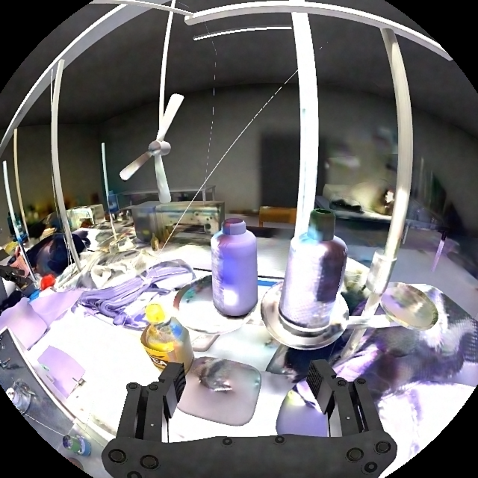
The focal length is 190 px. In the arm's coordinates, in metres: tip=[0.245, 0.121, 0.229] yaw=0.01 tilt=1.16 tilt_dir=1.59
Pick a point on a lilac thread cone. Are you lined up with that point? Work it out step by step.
Lilac thread cone: at (226, 276)
Going straight down, the gripper lands at: (244, 441)
Offset right in the picture ≈ -0.019 m
Offset up in the picture ≈ 0.125 m
Picture right, in the arm's axes = (cos(yaw), sin(yaw)) = (cos(0.01), sin(0.01)) = (1.000, 0.010)
Picture up, in the arm's axes = (-sin(yaw), cos(yaw)) = (-0.010, 1.000)
Move = offset right · picture right + offset up · picture up = -0.019 · (1.000, 0.010) + 0.125 · (-0.010, 1.000) = (-0.020, 0.125) m
Goal = tip + move = (0.245, 0.121) + (-0.020, 0.125) = (0.225, 0.246) m
Length of the move = √((-0.020)² + 0.125²) = 0.127 m
Lined up (within 0.02 m)? 0.127 ≥ 0.02, so no
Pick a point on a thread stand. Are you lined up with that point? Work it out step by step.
Thread stand: at (415, 314)
Going straight down, the gripper lands at: (244, 441)
Offset right in the picture ≈ 0.272 m
Offset up in the picture ≈ 0.080 m
Picture right, in the arm's axes = (cos(yaw), sin(yaw)) = (cos(0.01), sin(0.01)) = (1.000, 0.010)
Picture up, in the arm's axes = (-sin(yaw), cos(yaw)) = (-0.010, 1.000)
Move = offset right · picture right + offset up · picture up = 0.272 · (1.000, 0.010) + 0.080 · (-0.010, 1.000) = (0.271, 0.083) m
Goal = tip + move = (0.245, 0.121) + (0.271, 0.083) = (0.516, 0.204) m
Length of the move = √(0.271² + 0.083²) = 0.283 m
Lined up (within 0.02 m)? 0.283 ≥ 0.02, so no
